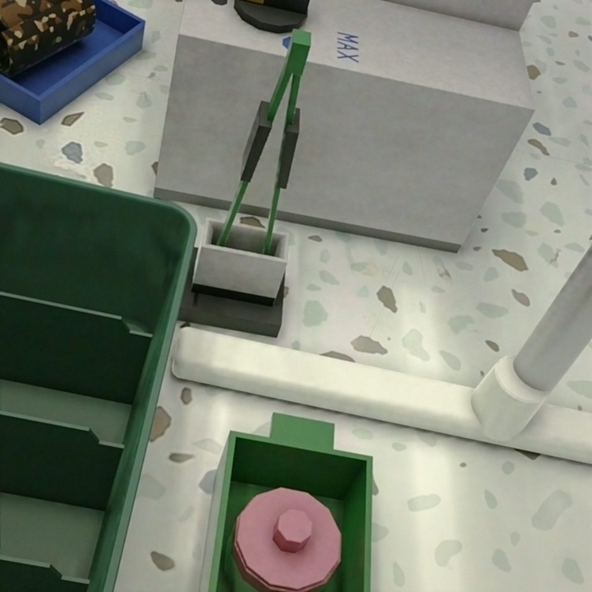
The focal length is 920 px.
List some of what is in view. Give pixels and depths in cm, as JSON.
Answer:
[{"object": "tweezers", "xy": [261, 129], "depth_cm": 41.9}, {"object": "pink lid", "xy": [278, 541], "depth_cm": 40.0}]

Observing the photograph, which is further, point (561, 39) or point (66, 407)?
point (561, 39)

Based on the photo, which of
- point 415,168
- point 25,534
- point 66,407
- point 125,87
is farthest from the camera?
point 125,87

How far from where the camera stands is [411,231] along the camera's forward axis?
578 mm

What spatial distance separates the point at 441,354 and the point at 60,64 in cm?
31.6

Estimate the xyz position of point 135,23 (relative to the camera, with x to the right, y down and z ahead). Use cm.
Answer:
(-11.1, -18.8, 64.0)

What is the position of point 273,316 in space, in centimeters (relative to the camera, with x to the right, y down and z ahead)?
(-1.2, 1.1, 51.1)

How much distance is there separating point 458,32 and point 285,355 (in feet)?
0.701

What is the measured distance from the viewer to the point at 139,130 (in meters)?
0.598

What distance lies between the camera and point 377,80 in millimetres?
491

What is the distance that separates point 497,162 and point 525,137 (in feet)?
0.561

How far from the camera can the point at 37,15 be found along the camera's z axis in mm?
576

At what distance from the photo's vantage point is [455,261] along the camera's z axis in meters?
0.589

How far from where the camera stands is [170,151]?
0.534m

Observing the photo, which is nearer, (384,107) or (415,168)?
(384,107)

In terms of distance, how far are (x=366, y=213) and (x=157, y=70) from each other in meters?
0.189

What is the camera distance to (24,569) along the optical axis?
34.2 centimetres

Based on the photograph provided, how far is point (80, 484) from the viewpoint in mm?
411
